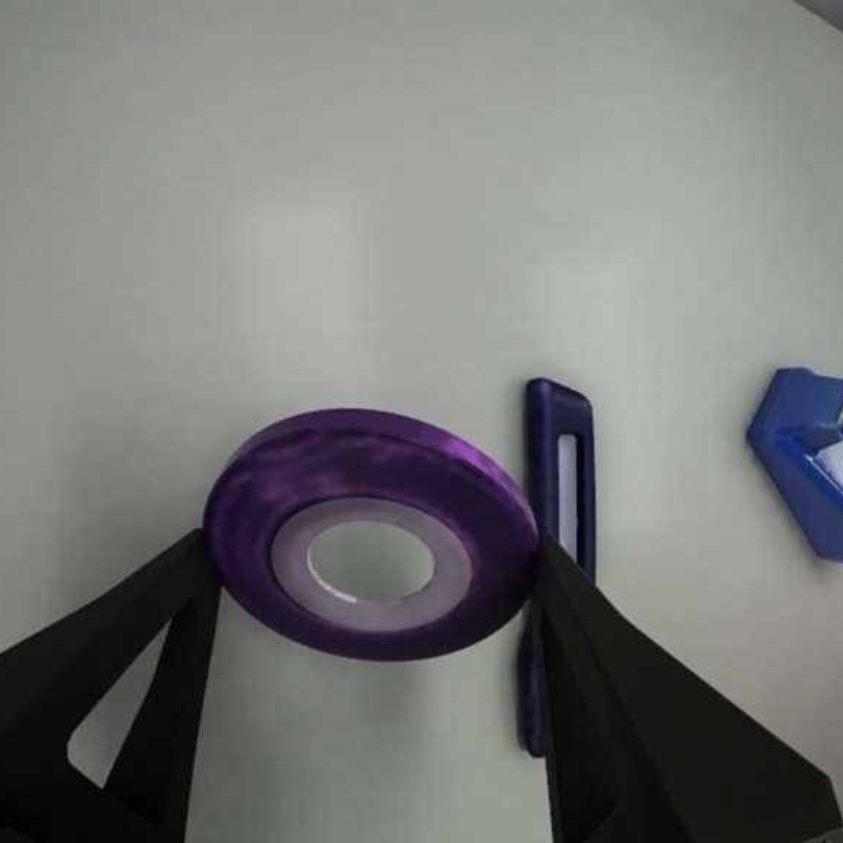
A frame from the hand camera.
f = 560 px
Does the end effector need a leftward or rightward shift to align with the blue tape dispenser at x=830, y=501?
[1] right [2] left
[1]
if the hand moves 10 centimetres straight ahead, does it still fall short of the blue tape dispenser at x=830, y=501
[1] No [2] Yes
[1]
